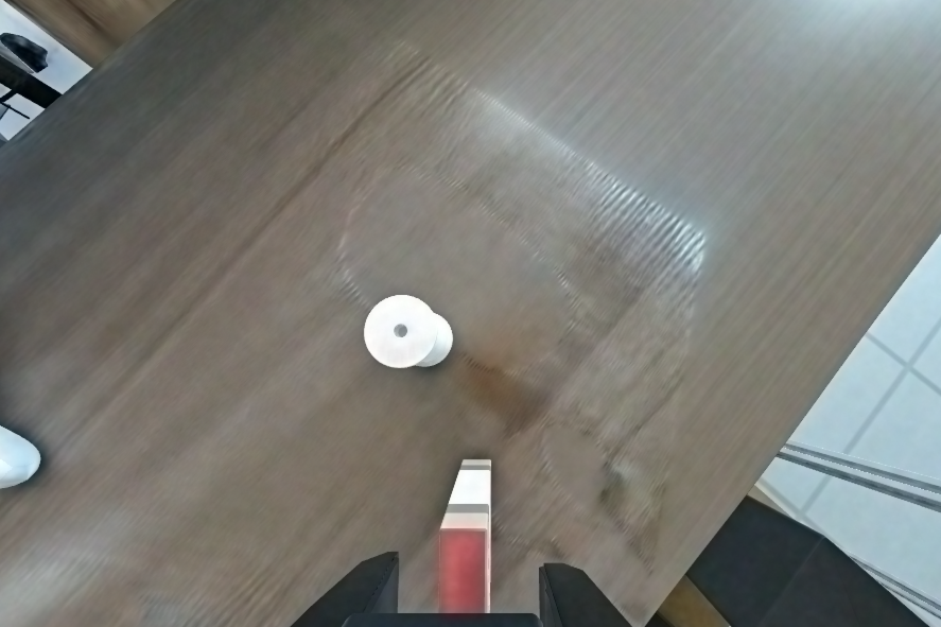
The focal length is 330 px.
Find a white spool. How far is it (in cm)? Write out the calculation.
Pixel: (400, 320)
Opposite edges: (408, 295), (408, 367)
Span in the image = 367 - 295 = 72 px
Real span ≈ 2.9 cm
Depth = focal length * real span / span in the image = 330 * 2.9 / 72 = 13.3 cm
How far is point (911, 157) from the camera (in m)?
0.20
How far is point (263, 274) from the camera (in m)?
0.19
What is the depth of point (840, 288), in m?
0.19
